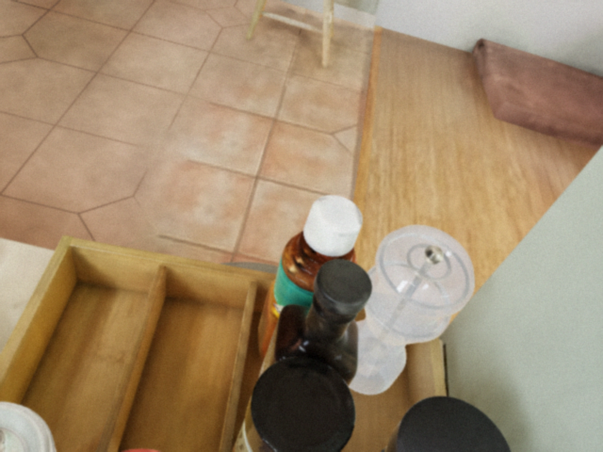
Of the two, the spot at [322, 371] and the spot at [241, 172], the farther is the spot at [241, 172].
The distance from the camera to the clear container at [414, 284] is 0.3 metres.
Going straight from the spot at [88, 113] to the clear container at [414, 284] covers 1.9 metres.
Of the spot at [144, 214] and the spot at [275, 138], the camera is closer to the spot at [144, 214].
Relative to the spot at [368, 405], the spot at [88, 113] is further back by 1.5 metres.
